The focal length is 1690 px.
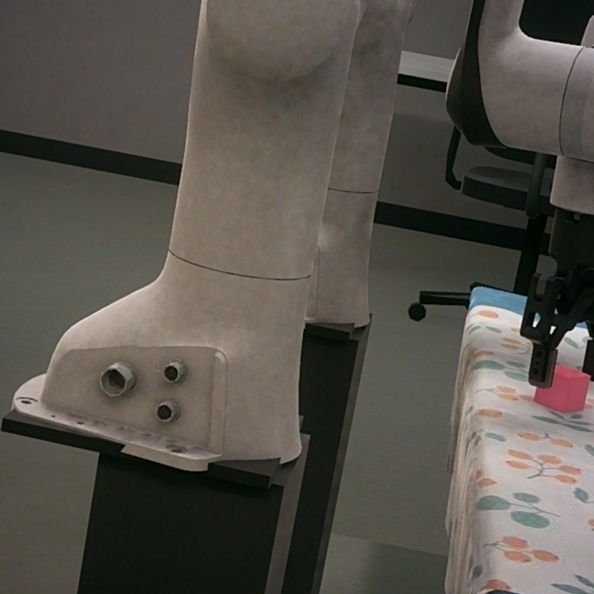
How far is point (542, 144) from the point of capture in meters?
1.451

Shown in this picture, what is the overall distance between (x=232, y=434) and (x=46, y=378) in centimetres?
15.3

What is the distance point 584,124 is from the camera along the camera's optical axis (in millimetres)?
1417

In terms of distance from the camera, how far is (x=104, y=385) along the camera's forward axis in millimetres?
1243

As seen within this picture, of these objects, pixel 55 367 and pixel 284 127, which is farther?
pixel 55 367

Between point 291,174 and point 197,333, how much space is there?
13.5 cm

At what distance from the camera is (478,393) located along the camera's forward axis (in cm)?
160.0

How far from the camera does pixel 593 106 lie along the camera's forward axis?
1.410 metres

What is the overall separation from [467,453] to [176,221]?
37.2 centimetres

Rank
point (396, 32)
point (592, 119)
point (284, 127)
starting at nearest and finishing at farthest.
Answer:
1. point (284, 127)
2. point (592, 119)
3. point (396, 32)

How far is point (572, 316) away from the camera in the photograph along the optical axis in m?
1.534

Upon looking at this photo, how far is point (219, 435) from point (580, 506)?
0.292m

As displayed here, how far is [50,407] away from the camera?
127.6cm

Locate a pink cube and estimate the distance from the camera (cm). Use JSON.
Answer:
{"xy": [572, 382], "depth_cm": 157.4}

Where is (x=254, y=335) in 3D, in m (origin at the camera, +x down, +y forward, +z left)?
(0.028, 1.242, 0.031)

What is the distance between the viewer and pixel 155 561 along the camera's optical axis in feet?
4.153

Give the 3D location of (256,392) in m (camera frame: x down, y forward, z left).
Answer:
(0.071, 1.250, 0.030)

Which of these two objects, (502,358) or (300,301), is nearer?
(300,301)
